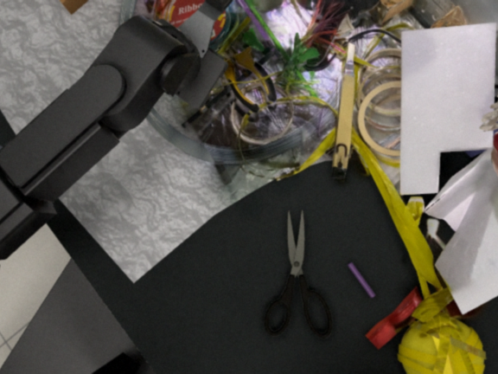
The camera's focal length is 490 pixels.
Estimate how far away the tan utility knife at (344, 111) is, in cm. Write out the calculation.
Physical size ≈ 18.3 cm
Edge pixels: (338, 178), (352, 44)
Apparent size = √((352 - 338)² + (178 - 44)²) = 135 px
Depth = focal length × physical size / apparent size = 490 × 18.3 / 135 = 66.4 cm
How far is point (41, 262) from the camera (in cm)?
145.5
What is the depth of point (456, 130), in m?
0.565
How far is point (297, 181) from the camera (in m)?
0.665
